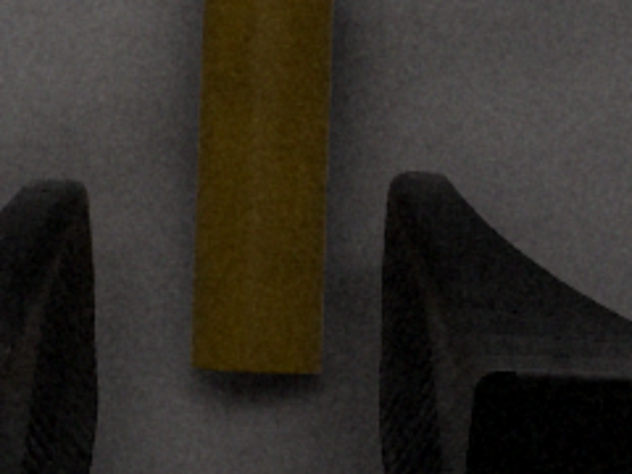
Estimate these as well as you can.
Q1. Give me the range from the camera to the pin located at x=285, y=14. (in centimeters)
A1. Roughly 18.2 cm.

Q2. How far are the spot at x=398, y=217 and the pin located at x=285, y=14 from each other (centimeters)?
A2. About 3.7 cm apart.

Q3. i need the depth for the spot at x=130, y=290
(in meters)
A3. That's 0.196 m.

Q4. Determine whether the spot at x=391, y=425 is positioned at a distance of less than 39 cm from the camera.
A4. yes

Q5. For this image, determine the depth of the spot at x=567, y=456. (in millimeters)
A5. I'd say 104 mm.

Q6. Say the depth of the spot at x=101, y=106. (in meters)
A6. That's 0.197 m.

